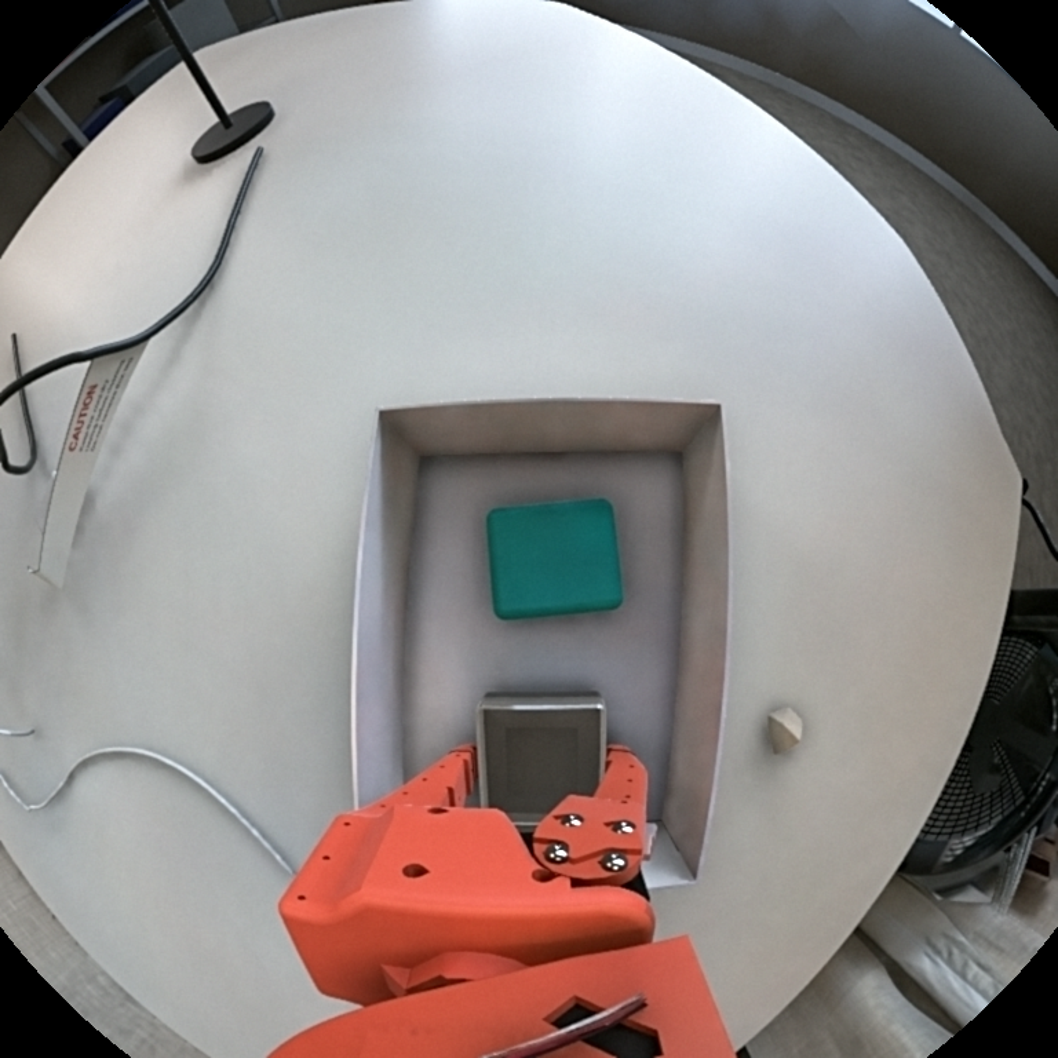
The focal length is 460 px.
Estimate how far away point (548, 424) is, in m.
0.156
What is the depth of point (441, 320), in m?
0.200
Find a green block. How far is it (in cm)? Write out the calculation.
Location: (582, 559)
Endpoints: (489, 565), (618, 553)
Span in the image = √((618 − 489)² + (565 − 553)²) = 130 px
Actual span ≈ 4.7 cm
Distance = focal length × actual span ÷ span in the image = 460 × 4.7 ÷ 130 = 16.6 cm
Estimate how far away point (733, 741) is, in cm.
16.5
